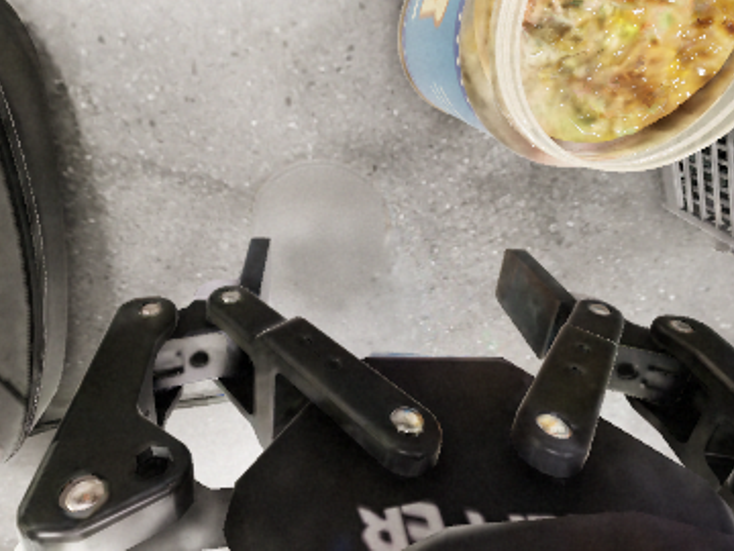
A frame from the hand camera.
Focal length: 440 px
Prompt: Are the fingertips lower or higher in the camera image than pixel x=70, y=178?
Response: Lower.

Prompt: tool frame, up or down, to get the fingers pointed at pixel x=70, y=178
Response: Up.

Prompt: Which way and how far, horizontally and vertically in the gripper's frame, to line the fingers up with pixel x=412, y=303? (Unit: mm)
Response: Right 33 mm; down 72 mm.

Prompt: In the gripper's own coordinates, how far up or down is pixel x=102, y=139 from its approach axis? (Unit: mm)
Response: Up 30 mm.

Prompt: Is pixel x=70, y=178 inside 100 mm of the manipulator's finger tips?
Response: No.

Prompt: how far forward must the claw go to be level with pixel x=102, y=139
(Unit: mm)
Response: About 69 mm.

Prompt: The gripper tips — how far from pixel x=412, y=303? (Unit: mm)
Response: About 106 mm.

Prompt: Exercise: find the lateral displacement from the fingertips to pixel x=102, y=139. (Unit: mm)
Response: Left 132 mm.

